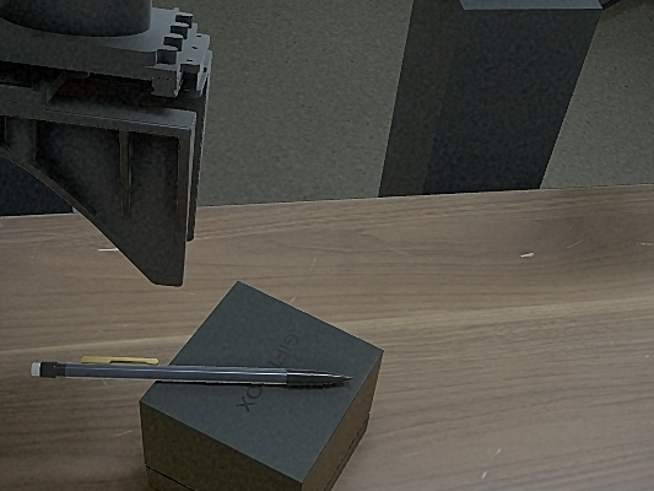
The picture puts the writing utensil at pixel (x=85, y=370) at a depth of 0.457m.
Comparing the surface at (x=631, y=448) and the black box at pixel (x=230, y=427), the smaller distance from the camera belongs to the black box at pixel (x=230, y=427).
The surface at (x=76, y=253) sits 0.617m from the camera.
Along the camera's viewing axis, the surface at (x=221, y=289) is 0.607m out.
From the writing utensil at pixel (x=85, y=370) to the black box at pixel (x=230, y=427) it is 0.073m.
